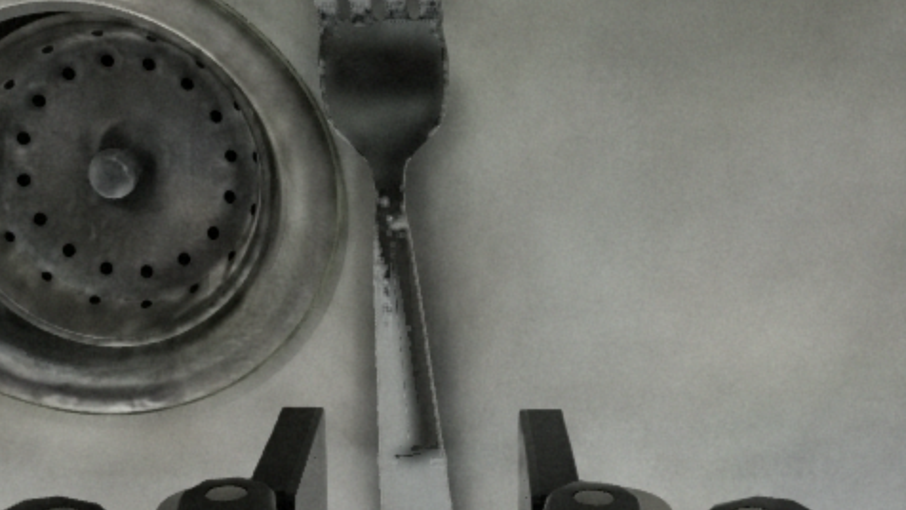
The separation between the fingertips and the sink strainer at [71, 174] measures 155 millimeters.
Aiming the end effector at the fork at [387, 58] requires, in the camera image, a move up.
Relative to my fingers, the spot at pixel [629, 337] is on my right.
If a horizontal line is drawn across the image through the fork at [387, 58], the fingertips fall below it.
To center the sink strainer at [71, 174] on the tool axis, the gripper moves 91 millimeters left and 29 millimeters up.
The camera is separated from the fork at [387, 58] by 265 millimeters.
